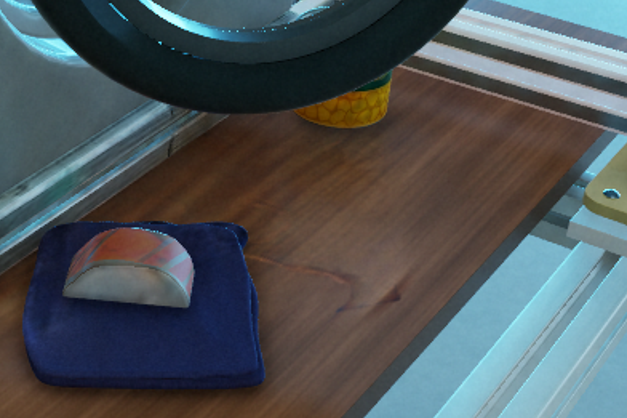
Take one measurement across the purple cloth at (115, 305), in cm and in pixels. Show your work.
Actual size ≈ 12.0 cm
Edges: (23, 305), (259, 305)
Size in the image = 259 - 23 = 236 px
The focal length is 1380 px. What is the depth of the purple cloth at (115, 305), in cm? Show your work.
Distance = focal length * actual size / size in the image = 1380 * 12.0 / 236 = 70.2 cm
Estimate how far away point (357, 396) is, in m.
0.663
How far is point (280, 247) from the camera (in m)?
0.766
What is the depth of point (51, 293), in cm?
70.2
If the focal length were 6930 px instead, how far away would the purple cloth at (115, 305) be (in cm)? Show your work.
Distance = focal length * actual size / size in the image = 6930 * 12.0 / 236 = 352.4 cm
